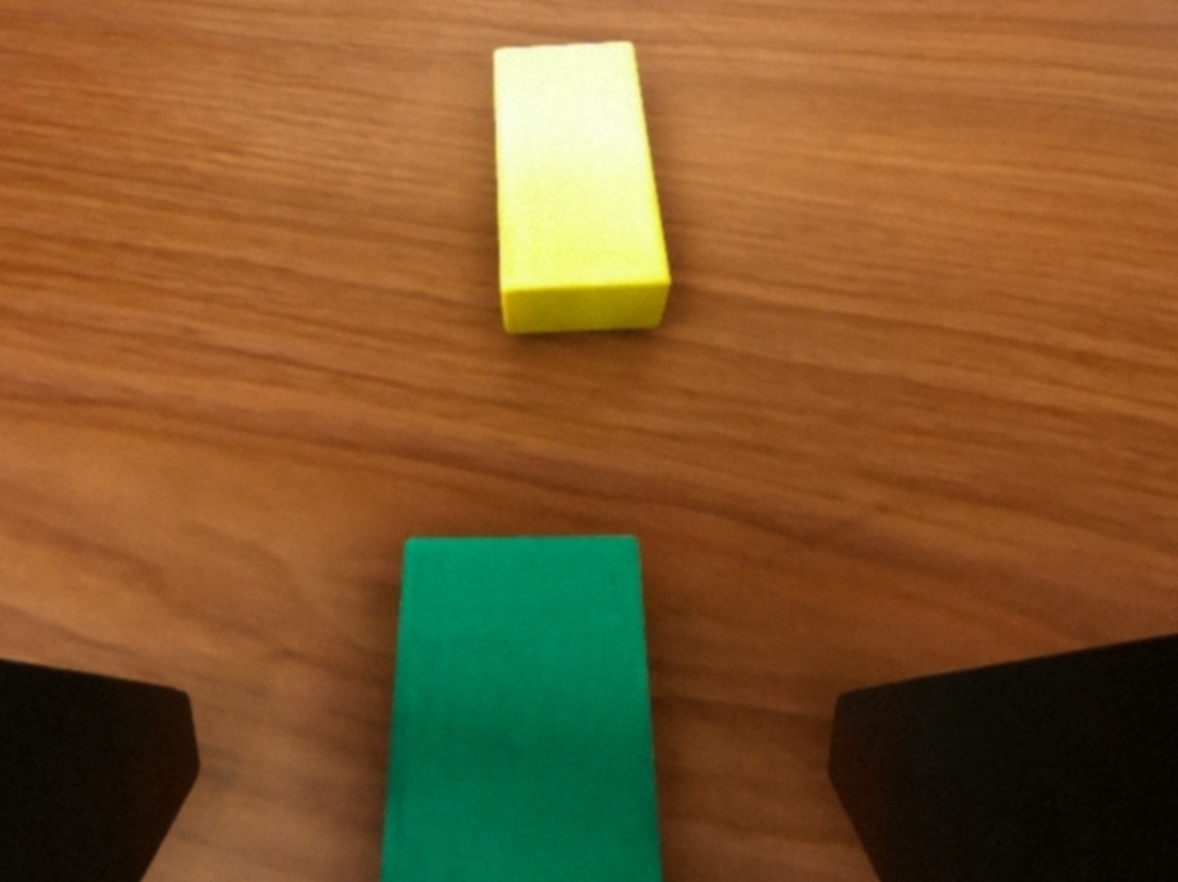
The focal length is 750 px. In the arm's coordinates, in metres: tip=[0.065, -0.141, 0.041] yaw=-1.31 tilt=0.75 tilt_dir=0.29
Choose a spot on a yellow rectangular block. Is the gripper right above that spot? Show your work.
Yellow rectangular block: at (573, 210)
Going straight down, the gripper lands at: (516, 731)
Gap right in the image ~ 0.009 m
Gap up in the image ~ 0.085 m
Image right, in the arm's axes = (cos(yaw), sin(yaw)) = (cos(-1.31), sin(-1.31)) = (0.258, -0.966)
Image up, in the arm's axes = (-sin(yaw), cos(yaw)) = (0.966, 0.258)
Move = gap right * image right + gap up * image up = 0.009 * (0.258, -0.966) + 0.085 * (0.966, 0.258) = (0.084, 0.013) m
Target = tip + move = (0.065, -0.141) + (0.084, 0.013) = (0.149, -0.128) m
Distance to move = sqrt(0.084**2 + 0.013**2) = 0.085 m
Lined up (within 0.02 m)? 0.085 >= 0.02, so no
